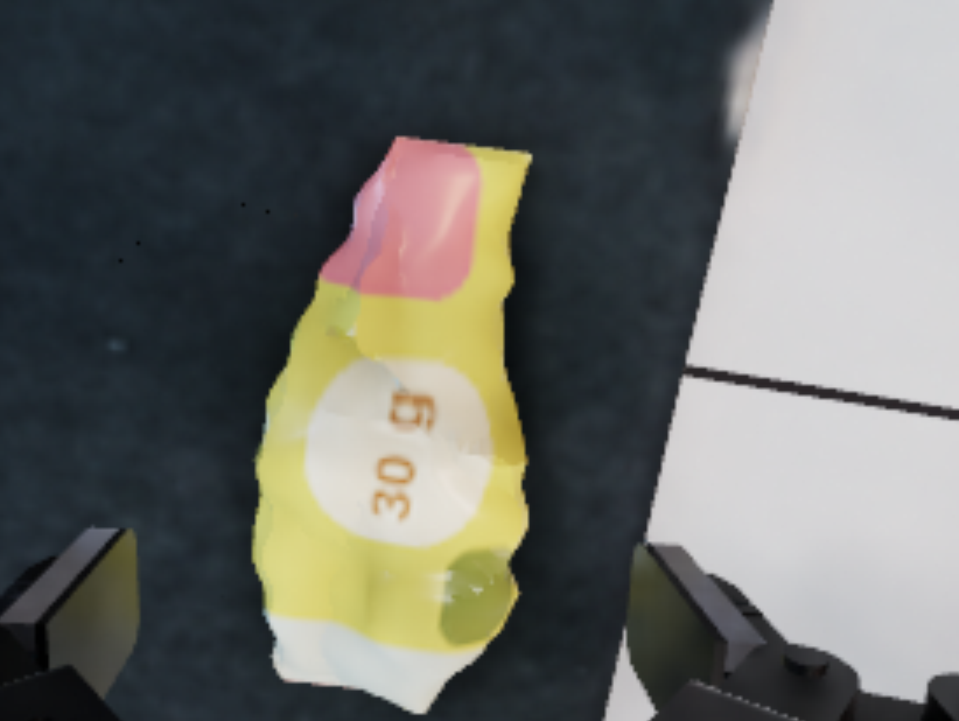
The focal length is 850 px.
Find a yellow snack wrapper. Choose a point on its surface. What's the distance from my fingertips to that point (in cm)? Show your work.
Where the fingertips would meet: pixel (384, 575), depth ~ 15.2 cm
Yellow snack wrapper: pixel (369, 551), depth ~ 19.3 cm
Forward = object depth - fingertip depth = 19.3 - 15.2 = 4.1 cm
Right of the fingertips ~ -0.4 cm
Down from the fingertips ~ 0.4 cm
Distance = sqrt(forward**2 + right**2 + down**2) = sqrt(4.1**2 + (-0.4)**2 + 0.4**2) = 4.1 cm
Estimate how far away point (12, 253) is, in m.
0.198
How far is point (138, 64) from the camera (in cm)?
19.0
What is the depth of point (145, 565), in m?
0.213
